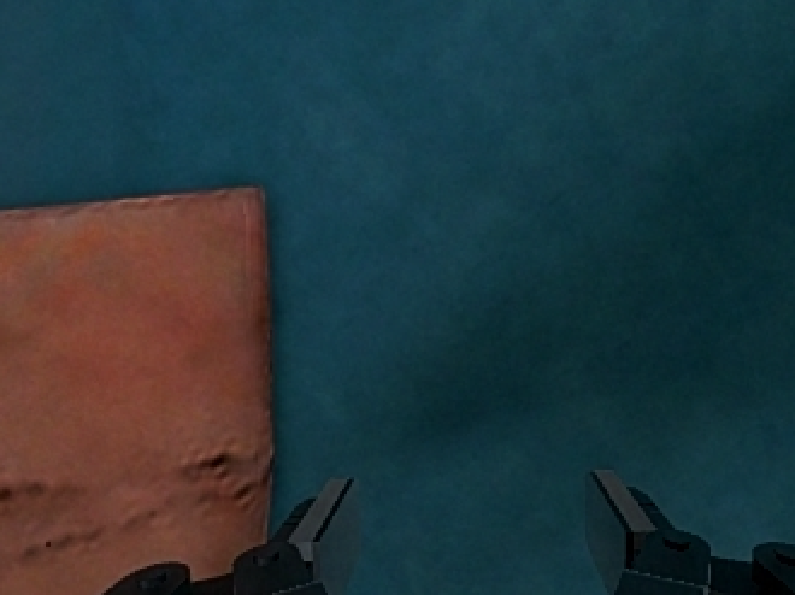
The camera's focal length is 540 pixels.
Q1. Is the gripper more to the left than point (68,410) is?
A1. No.

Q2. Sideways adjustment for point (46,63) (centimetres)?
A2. 13.8 cm left.

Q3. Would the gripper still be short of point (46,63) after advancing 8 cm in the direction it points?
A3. No.

